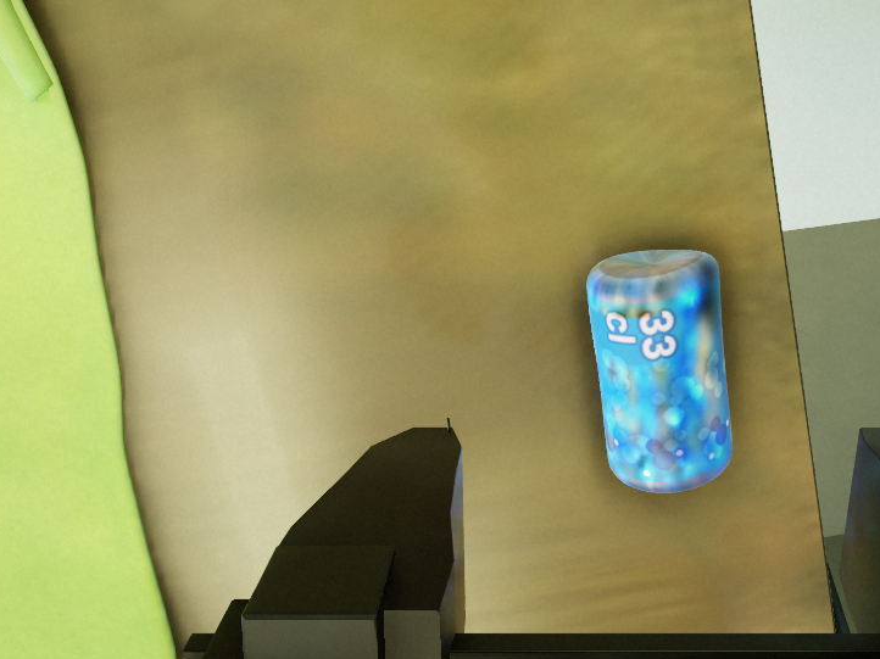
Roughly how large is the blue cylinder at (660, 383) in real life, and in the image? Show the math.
True size ≈ 4.0 cm
Endpoints: (650, 250), (670, 493)
Size in pixels = √((670 − 650)² + (493 − 250)²) = 244 px
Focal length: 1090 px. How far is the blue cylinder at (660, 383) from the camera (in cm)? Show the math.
Distance = focal length × true size ÷ size in pixels = 1090 × 4.0 ÷ 244 = 17.9 cm
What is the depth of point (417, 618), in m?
0.097
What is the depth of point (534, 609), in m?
0.211
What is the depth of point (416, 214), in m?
0.187
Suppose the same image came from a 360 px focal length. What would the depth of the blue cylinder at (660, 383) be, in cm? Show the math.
Distance = focal length × true size ÷ size in pixels = 360 × 4.0 ÷ 244 = 5.9 cm
